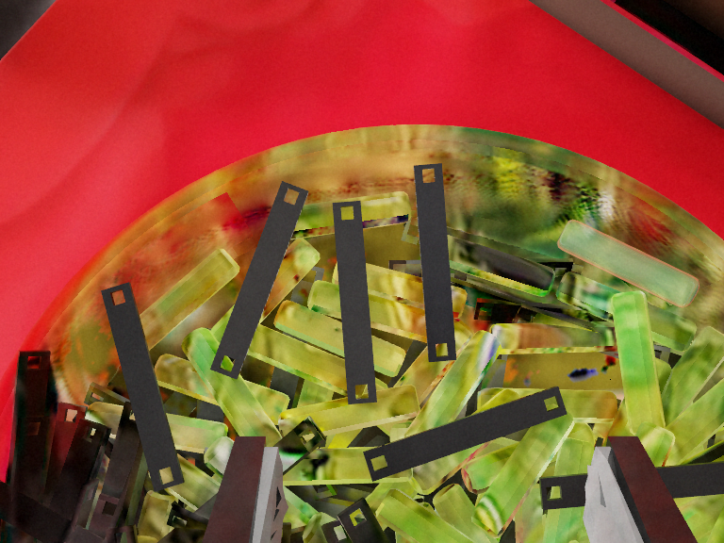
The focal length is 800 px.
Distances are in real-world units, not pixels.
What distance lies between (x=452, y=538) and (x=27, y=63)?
182mm

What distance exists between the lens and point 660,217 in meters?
0.210

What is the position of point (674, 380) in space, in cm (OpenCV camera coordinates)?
(8.6, 3.0, 21.9)

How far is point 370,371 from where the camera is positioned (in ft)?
0.678

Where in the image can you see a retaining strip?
(436, 278)

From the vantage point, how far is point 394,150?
21.1cm

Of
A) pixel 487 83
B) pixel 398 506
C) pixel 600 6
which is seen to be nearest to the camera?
pixel 398 506

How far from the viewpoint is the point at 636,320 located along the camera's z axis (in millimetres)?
210

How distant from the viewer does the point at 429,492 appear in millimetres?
206

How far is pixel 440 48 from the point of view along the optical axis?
0.788 feet

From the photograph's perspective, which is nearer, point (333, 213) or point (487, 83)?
point (333, 213)

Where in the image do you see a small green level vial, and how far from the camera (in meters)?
[625, 258], 0.212 meters

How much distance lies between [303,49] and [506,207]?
78mm

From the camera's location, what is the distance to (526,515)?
0.218 metres

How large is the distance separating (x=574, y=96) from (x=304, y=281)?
9.9 centimetres

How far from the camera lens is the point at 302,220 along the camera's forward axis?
0.706 ft

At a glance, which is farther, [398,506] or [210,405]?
[210,405]

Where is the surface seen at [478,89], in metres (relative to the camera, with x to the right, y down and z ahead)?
(0.035, -0.055, 0.240)
